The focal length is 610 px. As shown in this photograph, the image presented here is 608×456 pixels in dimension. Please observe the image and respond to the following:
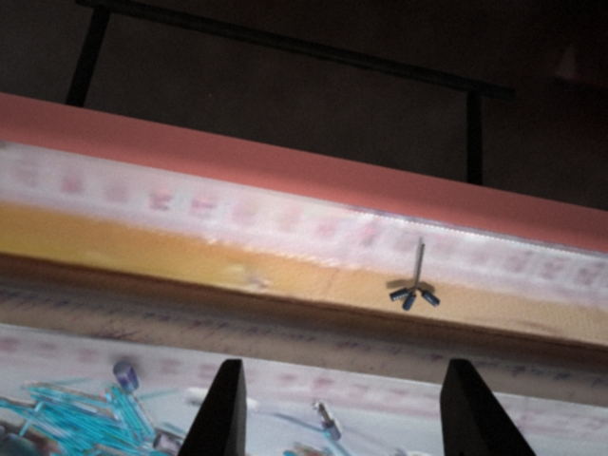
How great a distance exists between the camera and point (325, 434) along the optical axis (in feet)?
0.585

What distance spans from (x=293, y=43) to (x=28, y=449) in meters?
0.667

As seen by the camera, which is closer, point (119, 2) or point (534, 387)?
point (534, 387)

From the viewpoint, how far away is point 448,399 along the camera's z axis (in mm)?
109

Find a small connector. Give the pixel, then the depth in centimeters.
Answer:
(334, 433), 17.4 centimeters

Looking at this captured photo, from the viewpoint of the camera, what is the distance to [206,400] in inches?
3.78

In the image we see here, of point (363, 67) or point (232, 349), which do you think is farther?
point (363, 67)

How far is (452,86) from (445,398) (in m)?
0.746

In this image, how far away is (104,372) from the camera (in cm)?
16.0

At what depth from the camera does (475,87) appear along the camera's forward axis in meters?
0.806

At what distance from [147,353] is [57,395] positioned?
0.101 ft

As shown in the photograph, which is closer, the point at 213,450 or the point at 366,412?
the point at 213,450

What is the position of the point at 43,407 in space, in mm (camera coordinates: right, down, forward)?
(-72, 50, 169)

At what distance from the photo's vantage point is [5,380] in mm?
162

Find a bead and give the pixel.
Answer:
(125, 373)

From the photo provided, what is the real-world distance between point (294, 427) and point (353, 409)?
19 millimetres

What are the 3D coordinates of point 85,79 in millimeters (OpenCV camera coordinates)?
(-249, -169, 694)

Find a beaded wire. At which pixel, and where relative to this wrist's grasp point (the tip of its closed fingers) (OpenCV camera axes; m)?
(434, 303), offset (0.027, -0.007, 0.049)

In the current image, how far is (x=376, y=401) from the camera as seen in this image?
6.64 inches

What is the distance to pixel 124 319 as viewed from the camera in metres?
0.161
